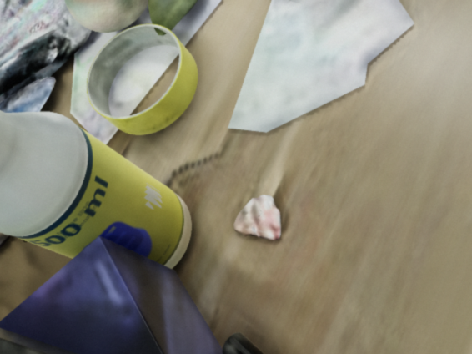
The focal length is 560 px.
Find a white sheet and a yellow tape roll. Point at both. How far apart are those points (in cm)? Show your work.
White sheet: pixel (303, 64), depth: about 39.3 cm
Yellow tape roll: pixel (182, 82), depth: about 40.8 cm
Difference across the image: about 8.8 cm
Depth difference = 40.8 - 39.3 = 1.5 cm
Straight-line distance = sqrt(difference across the image^2 + depth difference^2) = sqrt(8.8^2 + 1.5^2) = 8.9 cm
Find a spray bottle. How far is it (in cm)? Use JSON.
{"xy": [62, 184], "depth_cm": 27.3}
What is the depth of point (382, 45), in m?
0.374
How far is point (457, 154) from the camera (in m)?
0.331
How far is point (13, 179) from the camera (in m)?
0.262
